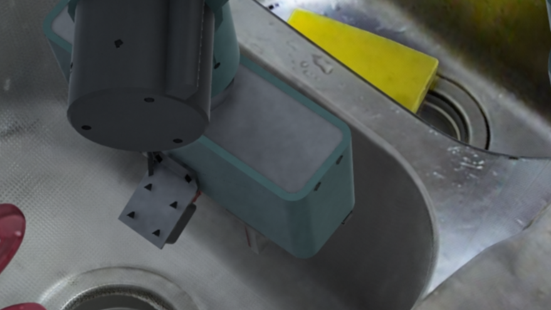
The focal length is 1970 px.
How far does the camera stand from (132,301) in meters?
1.360

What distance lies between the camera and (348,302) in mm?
1301

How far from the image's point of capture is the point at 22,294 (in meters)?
1.336

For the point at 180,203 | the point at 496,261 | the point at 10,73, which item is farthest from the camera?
the point at 10,73

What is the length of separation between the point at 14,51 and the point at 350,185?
506 mm

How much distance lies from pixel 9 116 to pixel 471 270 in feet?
1.430

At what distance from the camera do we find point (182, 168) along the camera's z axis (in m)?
0.933

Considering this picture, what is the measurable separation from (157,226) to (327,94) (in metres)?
0.296

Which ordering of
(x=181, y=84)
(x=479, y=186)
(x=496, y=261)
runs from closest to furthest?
(x=181, y=84), (x=496, y=261), (x=479, y=186)

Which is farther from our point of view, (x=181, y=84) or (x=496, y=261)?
(x=496, y=261)

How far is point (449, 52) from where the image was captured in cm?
143.2

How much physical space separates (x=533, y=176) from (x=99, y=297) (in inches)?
13.16

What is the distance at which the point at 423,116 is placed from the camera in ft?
4.667

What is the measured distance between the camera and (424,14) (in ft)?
4.730

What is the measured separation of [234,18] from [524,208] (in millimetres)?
231

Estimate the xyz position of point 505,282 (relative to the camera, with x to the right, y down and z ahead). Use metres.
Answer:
(0.127, 0.070, 1.093)

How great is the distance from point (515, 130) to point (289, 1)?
19.9cm

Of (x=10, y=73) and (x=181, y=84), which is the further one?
(x=10, y=73)

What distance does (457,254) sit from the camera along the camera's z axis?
1141 millimetres

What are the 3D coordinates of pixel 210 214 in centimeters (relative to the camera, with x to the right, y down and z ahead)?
(-4.5, 4.1, 135.8)

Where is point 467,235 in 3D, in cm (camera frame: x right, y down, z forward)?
(11.2, 4.7, 115.1)

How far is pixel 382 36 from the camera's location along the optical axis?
1.448 m
